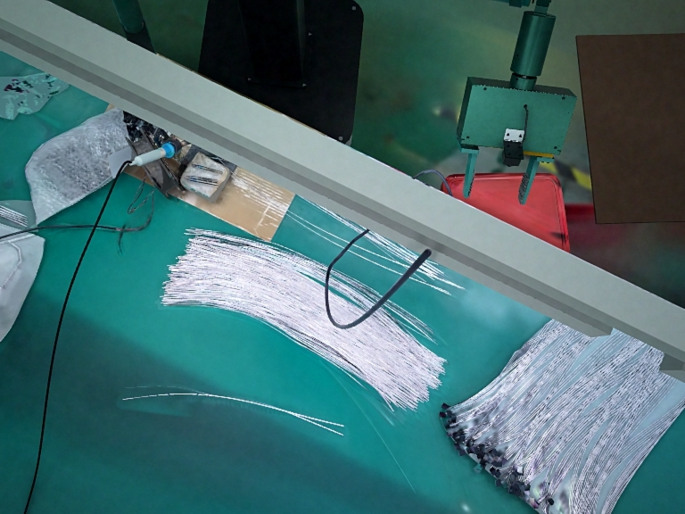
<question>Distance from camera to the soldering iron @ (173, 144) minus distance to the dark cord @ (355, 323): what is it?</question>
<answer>35 cm.</answer>
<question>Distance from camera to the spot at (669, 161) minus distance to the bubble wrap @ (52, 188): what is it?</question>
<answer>90 cm.</answer>
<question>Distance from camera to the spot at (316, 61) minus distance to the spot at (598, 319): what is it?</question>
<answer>136 cm.</answer>
